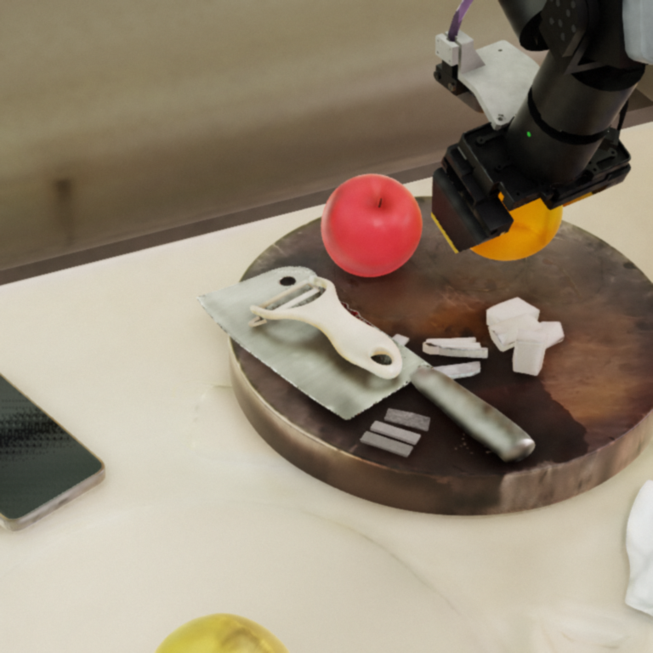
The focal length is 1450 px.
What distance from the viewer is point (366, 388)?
975 millimetres

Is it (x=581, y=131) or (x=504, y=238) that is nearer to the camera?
(x=581, y=131)

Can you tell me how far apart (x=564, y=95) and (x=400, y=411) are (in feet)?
0.768

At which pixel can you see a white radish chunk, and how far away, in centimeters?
[525,340], 98.1 centimeters

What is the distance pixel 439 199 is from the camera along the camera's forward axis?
99.2 centimetres

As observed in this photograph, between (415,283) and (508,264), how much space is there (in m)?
0.076

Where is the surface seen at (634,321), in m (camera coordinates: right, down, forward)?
(0.221, -0.003, 1.043)

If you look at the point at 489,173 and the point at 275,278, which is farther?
the point at 275,278

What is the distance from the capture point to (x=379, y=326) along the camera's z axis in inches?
40.79

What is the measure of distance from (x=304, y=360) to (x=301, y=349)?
12mm

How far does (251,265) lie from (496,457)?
26.3cm

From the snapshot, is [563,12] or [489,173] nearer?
[563,12]

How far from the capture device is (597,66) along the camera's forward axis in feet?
2.797

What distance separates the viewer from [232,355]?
1.012 m

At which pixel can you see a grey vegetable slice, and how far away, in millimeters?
(386,428), 950 millimeters

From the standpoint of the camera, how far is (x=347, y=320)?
1.006 meters

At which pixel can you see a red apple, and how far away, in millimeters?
[374, 240], 1038 millimeters

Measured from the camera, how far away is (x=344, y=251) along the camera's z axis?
1.046 m

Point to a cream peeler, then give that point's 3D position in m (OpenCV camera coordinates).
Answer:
(331,315), at (0.003, -0.007, 1.009)

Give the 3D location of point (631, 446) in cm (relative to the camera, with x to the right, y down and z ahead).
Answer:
(20.3, 8.0, 96.8)

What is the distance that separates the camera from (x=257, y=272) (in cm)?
108.5
